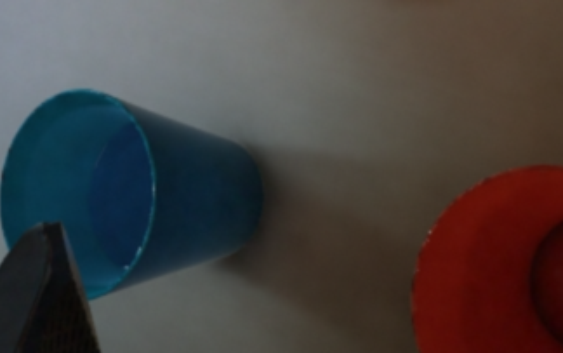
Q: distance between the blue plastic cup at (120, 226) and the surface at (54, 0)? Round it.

15 cm

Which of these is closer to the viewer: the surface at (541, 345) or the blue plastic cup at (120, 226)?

The surface at (541, 345)

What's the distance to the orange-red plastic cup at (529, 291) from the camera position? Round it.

28 cm

